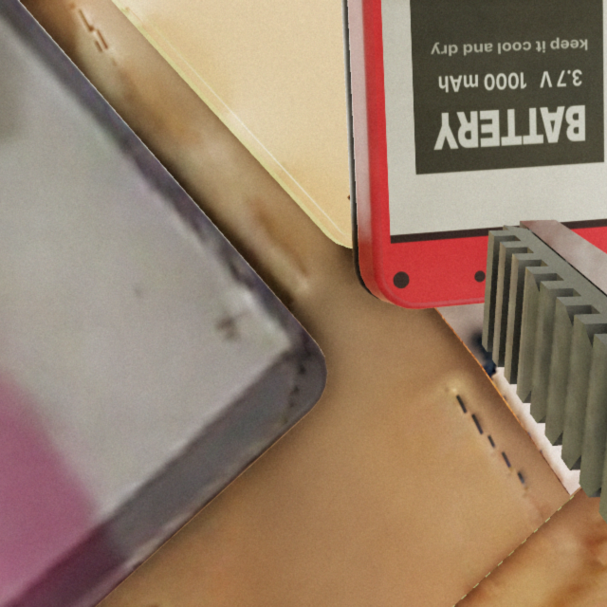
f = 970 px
Q: How far should the fingers shift up or down, in the wrist frame, to be in line with the spot at pixel 397,343?
A: 3.3 cm down
Q: What is the remaining forward travel for the fingers to reach the spot at pixel 397,343?
A: 6.9 cm
Q: With respect to the gripper, is the spot at pixel 565,98 located on the left or on the right?
A: Right
Q: how far is the spot at pixel 565,98 in front of gripper along the direction its pointing
A: 5.9 cm
